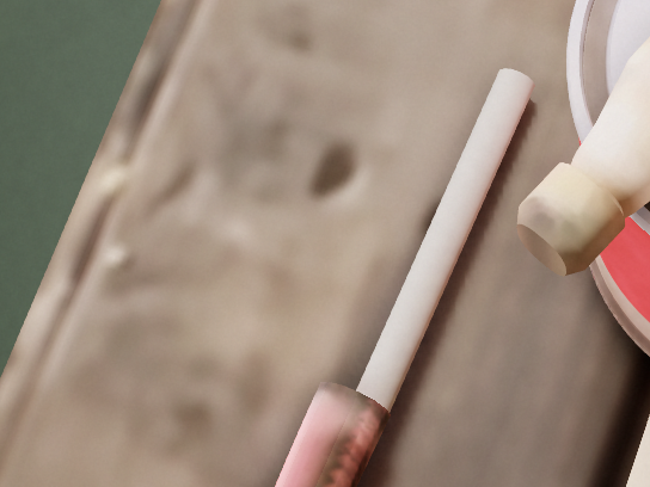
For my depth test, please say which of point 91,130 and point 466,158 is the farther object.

point 91,130

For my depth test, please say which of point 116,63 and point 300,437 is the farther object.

point 116,63

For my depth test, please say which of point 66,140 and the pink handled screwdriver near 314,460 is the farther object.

point 66,140

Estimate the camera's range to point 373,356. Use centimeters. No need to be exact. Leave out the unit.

57

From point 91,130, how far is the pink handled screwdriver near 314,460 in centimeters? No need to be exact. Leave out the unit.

46

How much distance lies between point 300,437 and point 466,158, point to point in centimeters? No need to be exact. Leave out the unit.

6

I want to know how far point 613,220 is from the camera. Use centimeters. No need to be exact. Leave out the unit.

50

